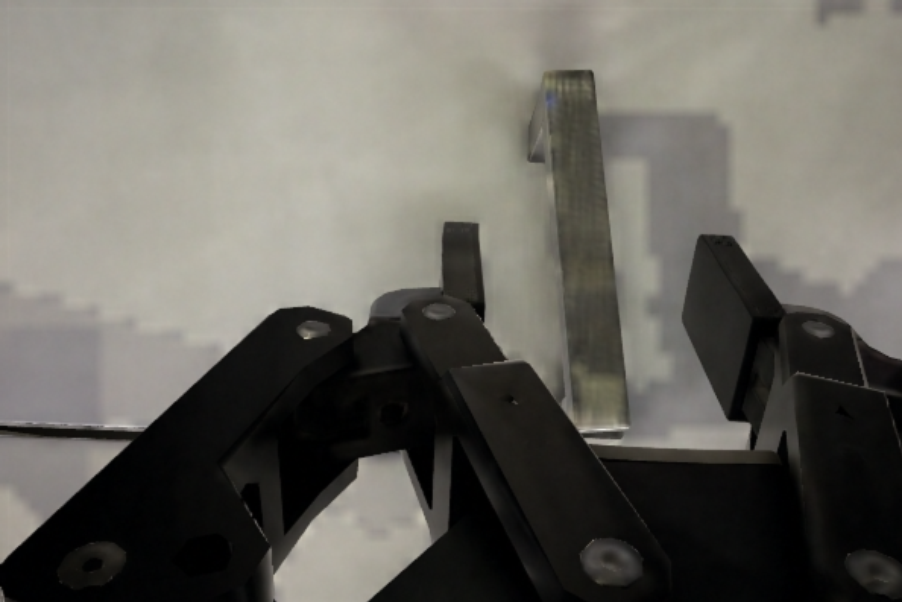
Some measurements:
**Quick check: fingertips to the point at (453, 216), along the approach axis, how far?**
4.9cm

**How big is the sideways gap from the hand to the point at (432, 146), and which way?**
left 3.4cm

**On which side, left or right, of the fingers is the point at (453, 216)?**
left

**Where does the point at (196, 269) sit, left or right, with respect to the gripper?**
left

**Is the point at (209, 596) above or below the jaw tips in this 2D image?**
below

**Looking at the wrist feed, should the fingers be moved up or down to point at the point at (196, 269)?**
down

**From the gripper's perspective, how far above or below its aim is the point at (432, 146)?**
up 0.8cm

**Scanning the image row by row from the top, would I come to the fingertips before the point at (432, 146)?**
no

